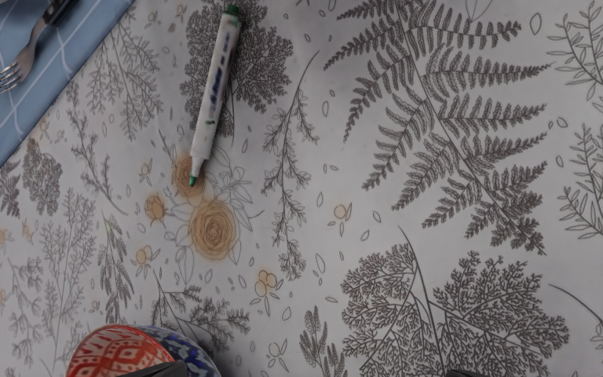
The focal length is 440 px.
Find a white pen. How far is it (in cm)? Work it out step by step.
Location: (228, 45)
Edge pixels: (191, 186), (235, 5)
Size in pixels = sqrt((235 - 191)^2 + (186 - 5)^2) = 186 px
True size: about 11.7 cm
Distance from the camera = focal length * true size / size in pixels = 440 * 11.7 / 186 = 27.7 cm
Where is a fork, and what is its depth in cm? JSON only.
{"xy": [60, 10], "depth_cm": 35.5}
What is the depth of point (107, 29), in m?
0.340
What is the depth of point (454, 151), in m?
0.214
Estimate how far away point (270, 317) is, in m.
0.266
